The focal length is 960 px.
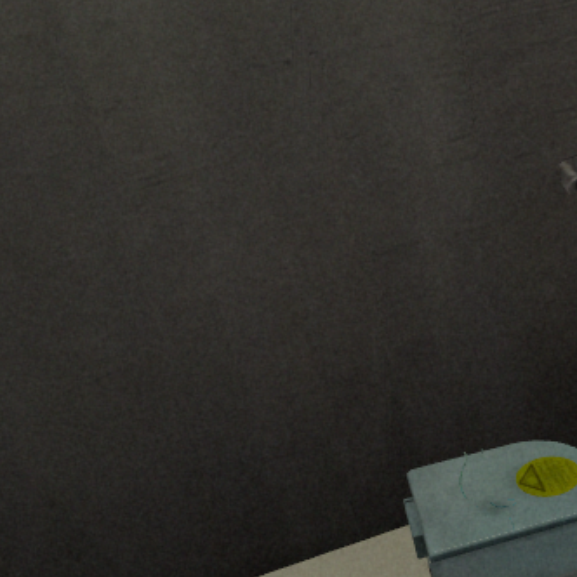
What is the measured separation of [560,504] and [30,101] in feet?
2.572

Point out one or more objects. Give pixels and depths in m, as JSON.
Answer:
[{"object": "blue toy oven", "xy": [523, 510], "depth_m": 0.860}]

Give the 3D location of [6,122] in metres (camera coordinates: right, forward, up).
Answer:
(-0.342, 1.210, 0.205)

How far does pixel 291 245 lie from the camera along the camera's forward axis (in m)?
1.314

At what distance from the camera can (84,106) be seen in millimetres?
1206

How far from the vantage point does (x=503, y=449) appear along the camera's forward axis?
37.46 inches

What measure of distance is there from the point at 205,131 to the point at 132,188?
118mm

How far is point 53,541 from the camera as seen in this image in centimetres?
141.8

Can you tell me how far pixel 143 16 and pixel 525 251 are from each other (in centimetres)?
62.7

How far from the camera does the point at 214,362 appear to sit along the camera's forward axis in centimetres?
137.1

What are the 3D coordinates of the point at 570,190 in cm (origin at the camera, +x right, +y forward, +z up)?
(32.6, 106.9, 11.3)

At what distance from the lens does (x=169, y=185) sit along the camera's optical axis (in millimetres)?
1273

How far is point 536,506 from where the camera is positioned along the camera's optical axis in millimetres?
860

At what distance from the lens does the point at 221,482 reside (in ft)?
4.682

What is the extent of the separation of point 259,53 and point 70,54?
0.748ft
